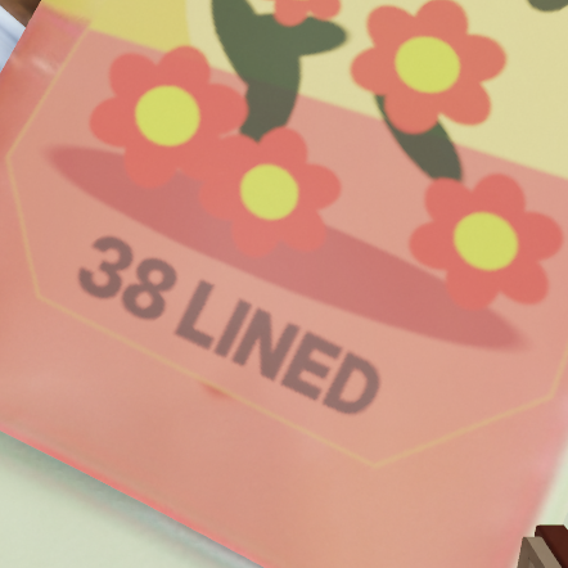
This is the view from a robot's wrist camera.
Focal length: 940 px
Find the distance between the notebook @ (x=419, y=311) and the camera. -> 214 mm
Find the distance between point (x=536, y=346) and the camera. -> 213 mm
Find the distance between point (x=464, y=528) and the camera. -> 206 mm
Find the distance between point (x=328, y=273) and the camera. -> 215 mm
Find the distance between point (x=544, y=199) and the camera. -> 219 mm
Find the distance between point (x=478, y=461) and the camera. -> 208 mm
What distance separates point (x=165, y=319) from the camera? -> 213 mm
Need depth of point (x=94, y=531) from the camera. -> 210 mm
